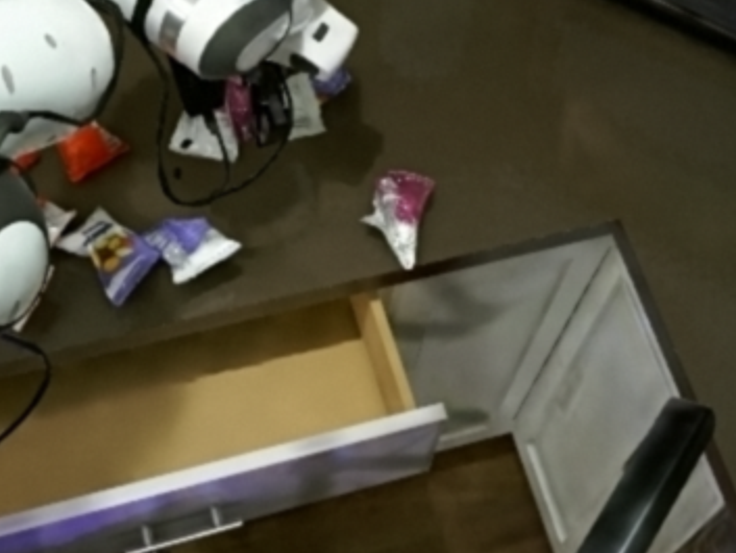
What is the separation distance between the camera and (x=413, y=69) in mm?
1637

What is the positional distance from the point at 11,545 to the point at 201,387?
304mm

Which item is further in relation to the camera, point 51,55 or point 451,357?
point 451,357

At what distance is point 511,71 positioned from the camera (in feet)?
5.41

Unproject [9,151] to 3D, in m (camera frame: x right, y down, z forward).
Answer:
(-0.241, -0.085, 0.920)

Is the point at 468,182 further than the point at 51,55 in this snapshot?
Yes

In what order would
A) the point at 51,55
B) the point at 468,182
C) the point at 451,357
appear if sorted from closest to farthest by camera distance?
the point at 51,55 → the point at 468,182 → the point at 451,357

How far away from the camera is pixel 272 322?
5.477 ft

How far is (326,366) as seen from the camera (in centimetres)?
164.9

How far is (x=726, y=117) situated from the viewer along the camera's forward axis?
1.65m

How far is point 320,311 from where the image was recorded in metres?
1.68

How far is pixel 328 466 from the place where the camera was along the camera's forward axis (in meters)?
1.50

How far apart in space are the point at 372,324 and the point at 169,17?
0.55m

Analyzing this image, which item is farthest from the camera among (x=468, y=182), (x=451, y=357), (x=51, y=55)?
(x=451, y=357)

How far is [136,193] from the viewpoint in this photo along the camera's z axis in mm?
1526

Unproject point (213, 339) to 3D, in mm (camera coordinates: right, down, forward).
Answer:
(-188, 77, 1653)

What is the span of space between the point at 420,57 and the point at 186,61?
529 millimetres

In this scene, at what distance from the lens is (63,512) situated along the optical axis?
54.94 inches

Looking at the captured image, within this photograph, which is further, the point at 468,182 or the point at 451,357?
the point at 451,357

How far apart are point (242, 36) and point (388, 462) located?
59.8 centimetres

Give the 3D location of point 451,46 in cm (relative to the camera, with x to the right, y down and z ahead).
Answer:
(10.5, -28.8, 165.8)

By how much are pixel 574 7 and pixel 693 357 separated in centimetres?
50.3

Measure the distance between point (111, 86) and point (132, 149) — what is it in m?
0.56
